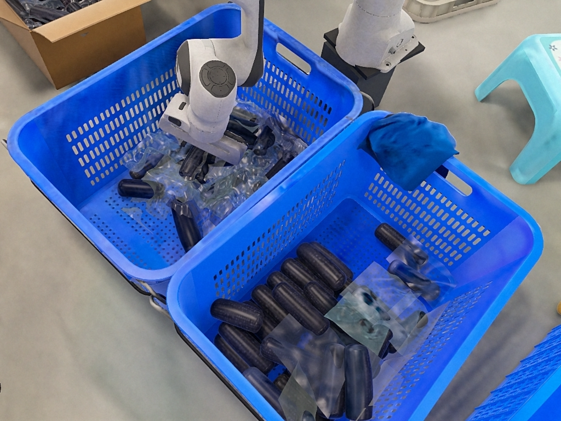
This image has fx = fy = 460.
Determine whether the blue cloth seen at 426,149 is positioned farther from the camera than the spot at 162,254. No.
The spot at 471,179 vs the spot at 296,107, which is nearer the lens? Out of the spot at 471,179 and the spot at 296,107, closest to the camera is the spot at 471,179.
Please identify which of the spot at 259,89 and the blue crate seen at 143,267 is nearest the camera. Between the blue crate seen at 143,267 and the spot at 259,89, the nearer to the camera turns out to be the blue crate seen at 143,267.
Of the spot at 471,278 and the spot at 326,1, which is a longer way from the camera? Of the spot at 471,278 and the spot at 326,1, the one farther from the camera is the spot at 326,1.
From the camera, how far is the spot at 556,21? Relative to the camera, the spot at 556,21 sits at a depth of 1614 mm.
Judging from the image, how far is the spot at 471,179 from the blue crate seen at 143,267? A straight line from the spot at 471,179 to the blue crate seen at 143,267 would be 716 mm long.
